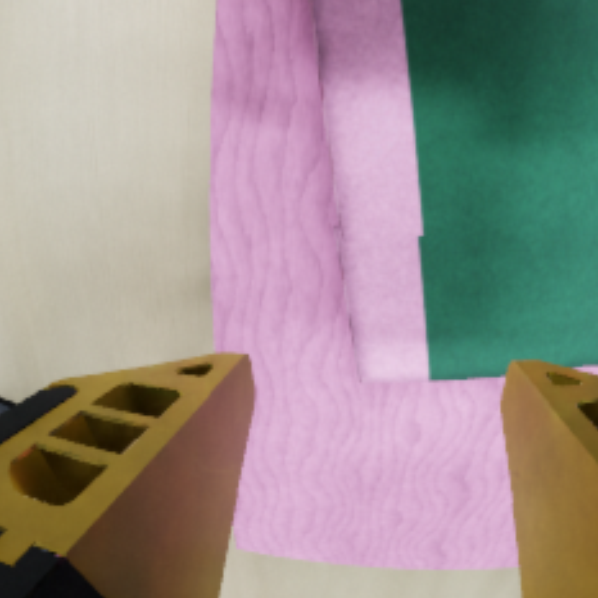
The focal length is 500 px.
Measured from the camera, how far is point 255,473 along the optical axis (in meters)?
0.23

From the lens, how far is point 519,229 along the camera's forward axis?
0.14 metres

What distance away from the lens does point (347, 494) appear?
8.82 inches

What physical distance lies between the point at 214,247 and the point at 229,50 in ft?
0.21

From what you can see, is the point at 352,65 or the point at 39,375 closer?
the point at 352,65

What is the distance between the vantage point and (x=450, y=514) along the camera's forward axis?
0.738 feet

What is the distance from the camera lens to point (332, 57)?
0.12m

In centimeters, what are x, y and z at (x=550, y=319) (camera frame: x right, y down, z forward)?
(8.1, 1.0, 15.1)

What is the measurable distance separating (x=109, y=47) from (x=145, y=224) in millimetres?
90

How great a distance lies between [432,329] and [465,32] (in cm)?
9.2

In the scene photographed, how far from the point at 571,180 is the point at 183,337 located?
0.22 metres

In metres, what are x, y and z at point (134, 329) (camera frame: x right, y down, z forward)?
(-0.096, 0.021, 0.286)

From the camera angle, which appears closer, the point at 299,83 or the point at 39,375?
the point at 299,83

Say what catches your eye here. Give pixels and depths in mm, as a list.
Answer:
- short trousers (517, 196): 132 mm

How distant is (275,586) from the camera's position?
16.97 inches

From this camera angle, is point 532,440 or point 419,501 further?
point 419,501

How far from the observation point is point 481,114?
121mm

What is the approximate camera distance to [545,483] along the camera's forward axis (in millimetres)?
70
